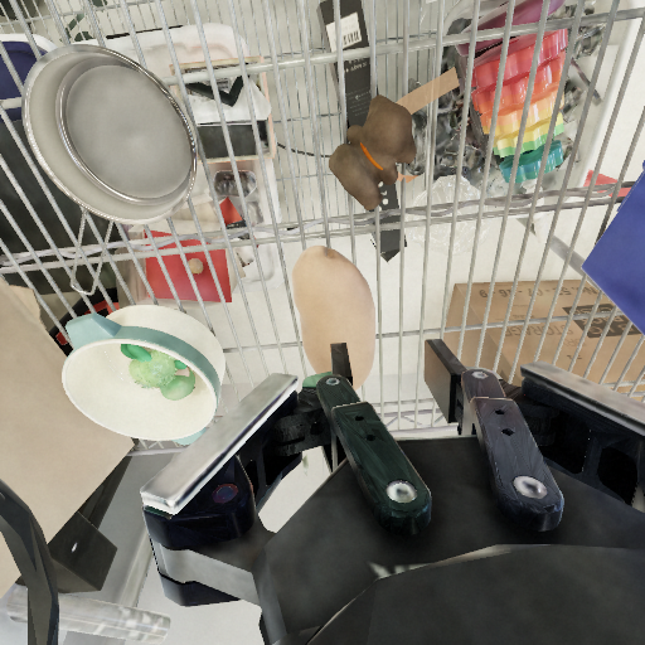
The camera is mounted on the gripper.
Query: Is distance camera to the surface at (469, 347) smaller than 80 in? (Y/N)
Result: Y
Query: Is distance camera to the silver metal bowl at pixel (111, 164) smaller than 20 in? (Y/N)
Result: Y
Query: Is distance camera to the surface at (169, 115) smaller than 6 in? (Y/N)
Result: N
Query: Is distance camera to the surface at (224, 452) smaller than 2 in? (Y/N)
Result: N
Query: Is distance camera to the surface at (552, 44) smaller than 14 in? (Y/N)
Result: N
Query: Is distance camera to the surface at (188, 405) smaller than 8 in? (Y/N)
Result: N
